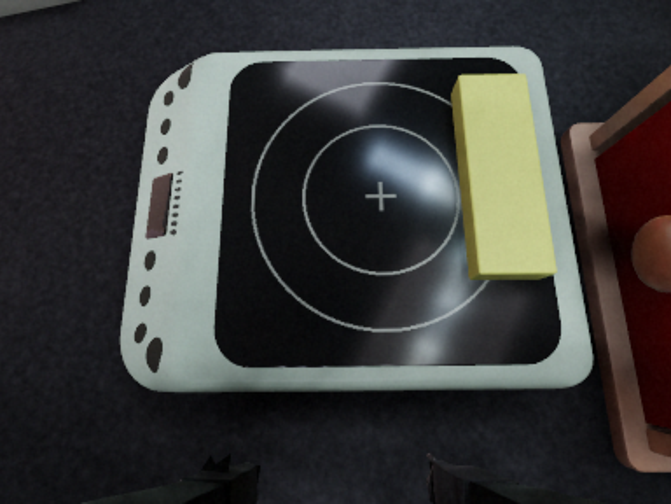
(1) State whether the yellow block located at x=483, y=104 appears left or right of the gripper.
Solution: Right
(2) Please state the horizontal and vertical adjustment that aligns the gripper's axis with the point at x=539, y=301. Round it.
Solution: Right: 7cm and up: 5cm
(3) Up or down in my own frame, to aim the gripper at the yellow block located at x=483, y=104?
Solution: Up
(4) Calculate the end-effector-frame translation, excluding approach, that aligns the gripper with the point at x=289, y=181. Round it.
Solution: Left: 2cm and up: 10cm
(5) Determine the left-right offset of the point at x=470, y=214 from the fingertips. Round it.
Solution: Right: 5cm
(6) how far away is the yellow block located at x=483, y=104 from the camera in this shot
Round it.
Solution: Roughly 14cm
